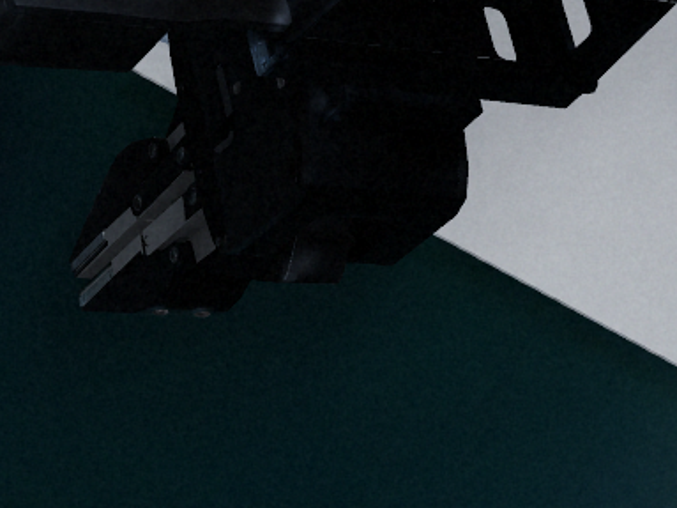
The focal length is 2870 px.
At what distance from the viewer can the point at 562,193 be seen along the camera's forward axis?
37.51 inches

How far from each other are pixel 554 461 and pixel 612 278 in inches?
2.62

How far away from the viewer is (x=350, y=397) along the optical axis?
3.017 feet

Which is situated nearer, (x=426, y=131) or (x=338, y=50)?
(x=338, y=50)

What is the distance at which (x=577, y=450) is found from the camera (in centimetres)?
91.7

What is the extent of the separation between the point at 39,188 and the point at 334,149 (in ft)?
0.786

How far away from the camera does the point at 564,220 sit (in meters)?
0.949

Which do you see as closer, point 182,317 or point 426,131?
point 426,131

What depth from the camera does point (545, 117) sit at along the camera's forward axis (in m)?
0.964

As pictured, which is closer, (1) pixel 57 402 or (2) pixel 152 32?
(2) pixel 152 32

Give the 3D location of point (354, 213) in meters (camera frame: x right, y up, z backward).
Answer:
(0.004, 0.010, -0.735)

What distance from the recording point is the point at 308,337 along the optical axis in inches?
36.51

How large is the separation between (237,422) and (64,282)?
0.242ft

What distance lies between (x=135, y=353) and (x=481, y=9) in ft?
0.727

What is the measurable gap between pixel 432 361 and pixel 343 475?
0.160 ft

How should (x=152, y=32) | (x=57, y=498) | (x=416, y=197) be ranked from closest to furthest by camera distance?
(x=152, y=32)
(x=416, y=197)
(x=57, y=498)

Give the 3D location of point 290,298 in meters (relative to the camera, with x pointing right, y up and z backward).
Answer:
(-0.015, -0.014, -0.933)

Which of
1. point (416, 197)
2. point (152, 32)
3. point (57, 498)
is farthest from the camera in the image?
point (57, 498)

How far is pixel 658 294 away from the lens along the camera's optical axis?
0.939 meters

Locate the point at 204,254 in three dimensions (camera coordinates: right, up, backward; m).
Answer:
(-0.037, 0.000, -0.786)

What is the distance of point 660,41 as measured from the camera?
3.214ft

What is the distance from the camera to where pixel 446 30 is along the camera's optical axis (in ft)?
2.420

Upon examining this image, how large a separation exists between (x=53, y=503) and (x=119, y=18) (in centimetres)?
27.9
